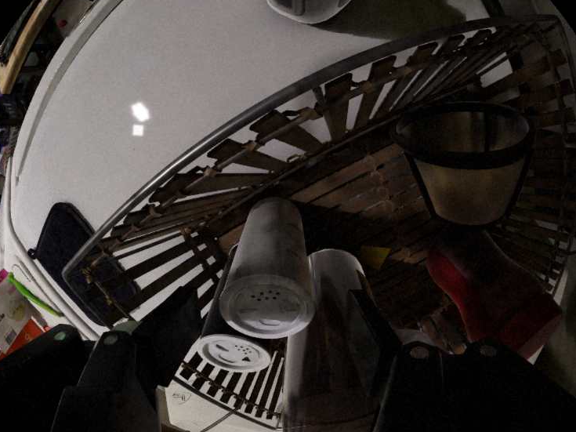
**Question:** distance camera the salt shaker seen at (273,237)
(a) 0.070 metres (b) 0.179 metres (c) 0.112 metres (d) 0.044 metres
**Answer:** c

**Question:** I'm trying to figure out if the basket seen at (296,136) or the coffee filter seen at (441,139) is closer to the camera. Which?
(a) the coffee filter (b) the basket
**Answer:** b

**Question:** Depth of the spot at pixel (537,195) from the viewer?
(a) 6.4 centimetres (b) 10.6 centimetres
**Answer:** b

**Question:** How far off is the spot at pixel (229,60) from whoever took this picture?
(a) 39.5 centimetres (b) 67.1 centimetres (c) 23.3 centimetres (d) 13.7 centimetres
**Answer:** d

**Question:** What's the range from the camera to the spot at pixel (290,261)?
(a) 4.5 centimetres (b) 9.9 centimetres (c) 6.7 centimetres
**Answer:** b

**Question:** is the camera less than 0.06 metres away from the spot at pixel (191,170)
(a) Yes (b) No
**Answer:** b

